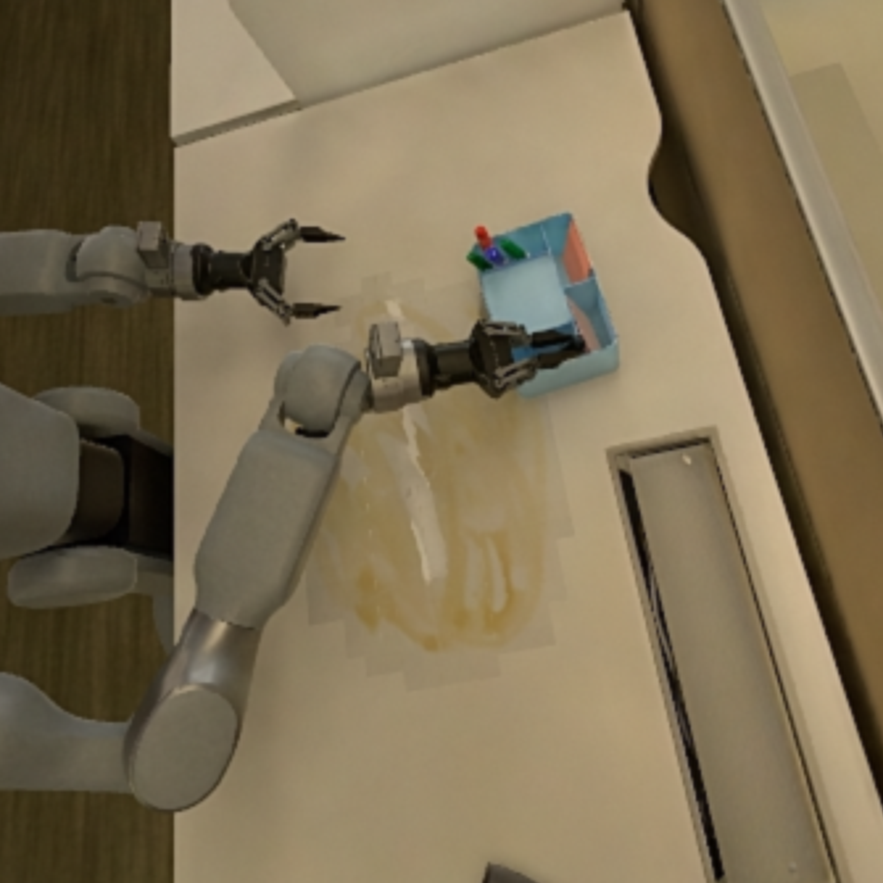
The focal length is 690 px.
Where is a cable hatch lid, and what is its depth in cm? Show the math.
Pixel: (681, 502)
Edges: (680, 685), (771, 662)
Size in pixels = sqrt((771 - 680)^2 + (685 - 662)^2) = 94 px
True size ≈ 10.4 cm
Distance from the camera = focal length * true size / size in pixels = 690 * 10.4 / 94 = 76.3 cm
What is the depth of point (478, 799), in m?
0.786
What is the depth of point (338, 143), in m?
1.141
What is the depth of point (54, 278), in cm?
89.0
